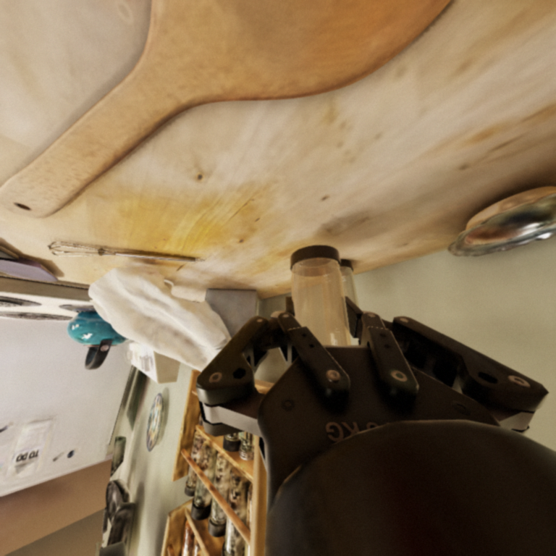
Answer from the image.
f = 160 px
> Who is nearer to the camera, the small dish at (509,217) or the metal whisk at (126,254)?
The small dish.
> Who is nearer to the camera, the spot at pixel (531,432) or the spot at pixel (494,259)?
The spot at pixel (531,432).
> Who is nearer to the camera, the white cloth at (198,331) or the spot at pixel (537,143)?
The spot at pixel (537,143).
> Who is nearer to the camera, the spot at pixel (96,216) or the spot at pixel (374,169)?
The spot at pixel (374,169).
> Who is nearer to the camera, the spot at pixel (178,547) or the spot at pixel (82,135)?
The spot at pixel (82,135).
